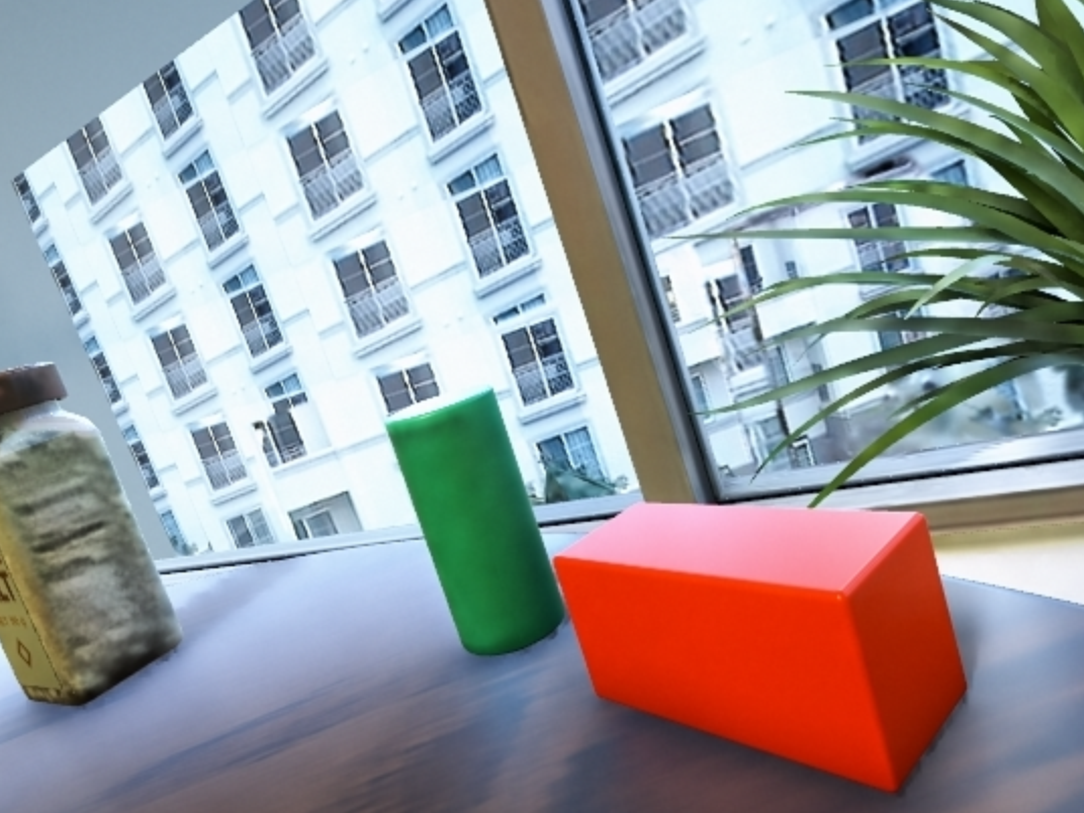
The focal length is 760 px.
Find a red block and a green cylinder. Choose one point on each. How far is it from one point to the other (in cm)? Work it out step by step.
Red block: at (783, 664), depth ≈ 11.3 cm
Green cylinder: at (472, 524), depth ≈ 17.9 cm
Difference in the image plane ≈ 5.0 cm
Depth difference = 17.9 - 11.3 = 6.6 cm
Distance = sqrt(difference in the image plane^2 + depth difference^2) = sqrt(5.0^2 + 6.6^2) = 8.3 cm
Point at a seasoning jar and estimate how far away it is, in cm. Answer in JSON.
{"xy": [51, 464], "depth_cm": 24.6}
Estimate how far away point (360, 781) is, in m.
0.153
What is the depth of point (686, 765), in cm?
12.7
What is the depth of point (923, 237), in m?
0.412
